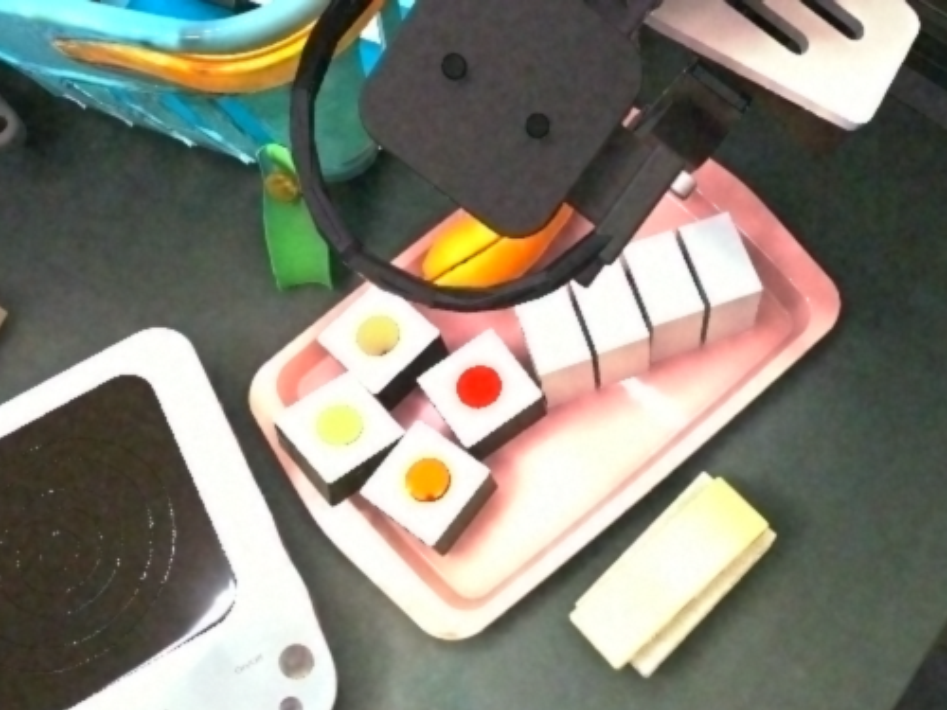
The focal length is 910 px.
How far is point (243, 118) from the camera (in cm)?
43.8
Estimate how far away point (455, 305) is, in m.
0.195
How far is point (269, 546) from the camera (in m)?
0.339
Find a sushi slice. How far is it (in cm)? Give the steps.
Location: (358, 434)
Endpoints: (299, 467), (377, 401)
Span in pixels = sqrt((377 - 299)**2 + (467 - 401)**2) = 102 px
True span ~ 4.0 cm
Depth = focal length * true span / span in pixels = 910 * 4.0 / 102 = 35.7 cm
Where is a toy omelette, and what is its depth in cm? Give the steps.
Location: (673, 553)
Endpoints: (592, 643), (744, 499)
Span in pixels = sqrt((744 - 592)**2 + (643 - 499)**2) = 209 px
True span ~ 7.5 cm
Depth = focal length * true span / span in pixels = 910 * 7.5 / 209 = 32.7 cm
